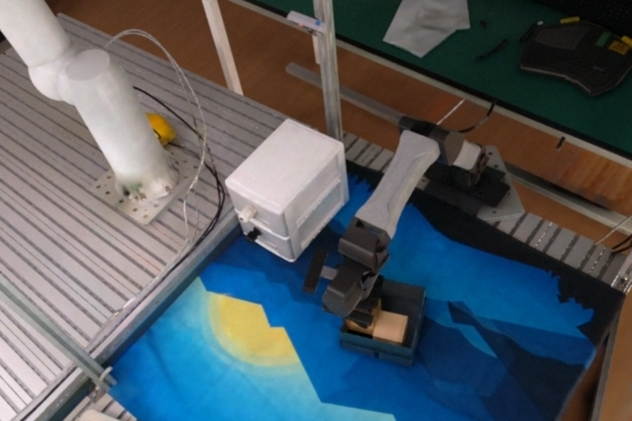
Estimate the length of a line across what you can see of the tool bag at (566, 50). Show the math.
Physical span ≈ 27.4 cm
Opposite edges: (530, 37), (626, 72)
Span in the image = √((626 - 530)² + (72 - 37)²) = 102 px
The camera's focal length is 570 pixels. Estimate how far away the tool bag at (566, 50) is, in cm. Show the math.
Distance from the camera = focal length × physical span / span in the image = 570 × 27.4 / 102 = 153.1 cm
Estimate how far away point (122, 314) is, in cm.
129.1
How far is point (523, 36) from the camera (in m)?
1.69
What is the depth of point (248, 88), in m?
2.94
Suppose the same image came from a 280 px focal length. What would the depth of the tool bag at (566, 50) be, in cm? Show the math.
Distance from the camera = focal length × physical span / span in the image = 280 × 27.4 / 102 = 75.2 cm
